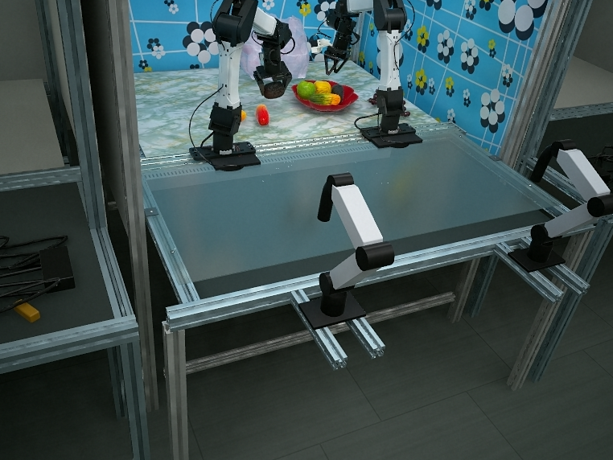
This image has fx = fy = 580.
The camera depth at the red flower shaped plate at (x=347, y=100) is 2.2 metres.
Looking through the camera, pixel (x=364, y=99) is about 2.3 metres away.
The z-distance from the camera to pixel (x=332, y=420) is 1.9 metres.
The camera is separated from pixel (x=401, y=24) by 1.9 metres.
The distance from the camera to pixel (x=338, y=121) comes out to 2.1 metres.
Of the pair pixel (x=495, y=332) and pixel (x=45, y=104), the one farther out is pixel (x=495, y=332).
